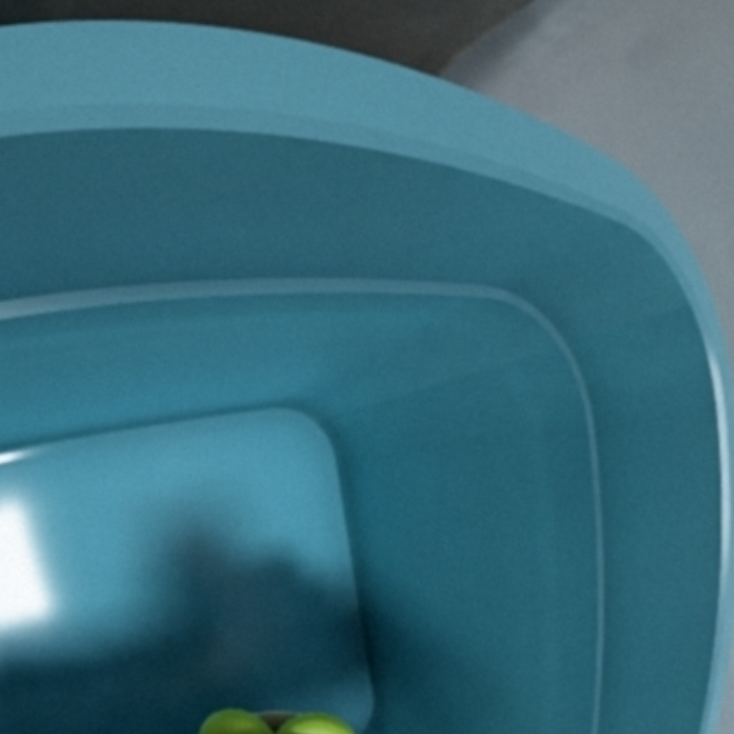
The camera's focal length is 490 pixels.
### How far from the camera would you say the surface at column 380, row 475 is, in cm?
The depth is 16.2 cm.

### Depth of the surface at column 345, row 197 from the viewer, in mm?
46 mm, roughly.

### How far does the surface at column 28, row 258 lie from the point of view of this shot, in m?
Estimated at 0.039 m.

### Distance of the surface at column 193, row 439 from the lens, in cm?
Approximately 15.8 cm.

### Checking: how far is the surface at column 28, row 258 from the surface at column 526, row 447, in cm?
Estimated: 10.5 cm.

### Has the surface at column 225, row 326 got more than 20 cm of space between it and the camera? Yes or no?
no

